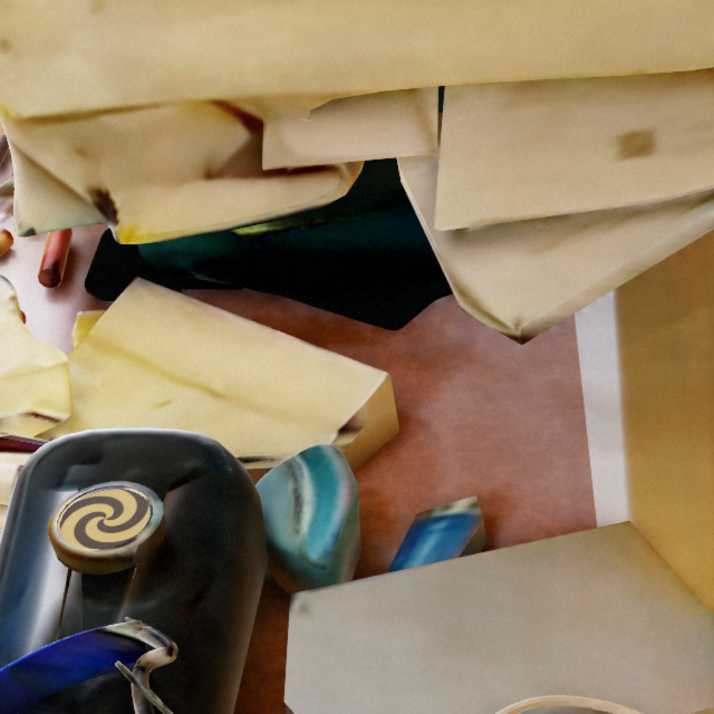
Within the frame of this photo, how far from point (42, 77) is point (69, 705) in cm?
27.3

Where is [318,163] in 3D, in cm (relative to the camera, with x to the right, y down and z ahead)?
(-1.4, -7.1, 69.7)

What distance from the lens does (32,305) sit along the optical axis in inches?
31.65

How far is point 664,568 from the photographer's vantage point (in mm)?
621

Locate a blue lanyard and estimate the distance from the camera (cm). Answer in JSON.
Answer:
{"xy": [107, 654], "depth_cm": 53.1}

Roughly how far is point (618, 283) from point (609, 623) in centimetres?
12.0

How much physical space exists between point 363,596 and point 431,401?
0.136 m

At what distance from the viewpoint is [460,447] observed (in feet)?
2.258

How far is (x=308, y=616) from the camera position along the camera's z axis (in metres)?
0.583

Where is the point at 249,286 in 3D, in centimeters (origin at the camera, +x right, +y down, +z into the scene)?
(-4.4, -2.9, 78.7)

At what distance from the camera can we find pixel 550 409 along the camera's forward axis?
2.295ft

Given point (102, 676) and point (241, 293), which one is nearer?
point (102, 676)

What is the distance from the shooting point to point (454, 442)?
0.691m

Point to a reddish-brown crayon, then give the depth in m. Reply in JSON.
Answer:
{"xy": [52, 250], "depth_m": 0.817}

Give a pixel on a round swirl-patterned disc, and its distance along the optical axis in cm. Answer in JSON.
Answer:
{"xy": [111, 544], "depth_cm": 57.1}

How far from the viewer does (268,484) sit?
0.642 metres

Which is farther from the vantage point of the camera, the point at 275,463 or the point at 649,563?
the point at 275,463

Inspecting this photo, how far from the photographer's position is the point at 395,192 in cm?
74.9

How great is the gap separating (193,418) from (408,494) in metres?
0.087

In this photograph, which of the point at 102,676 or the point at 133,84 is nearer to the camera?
the point at 102,676
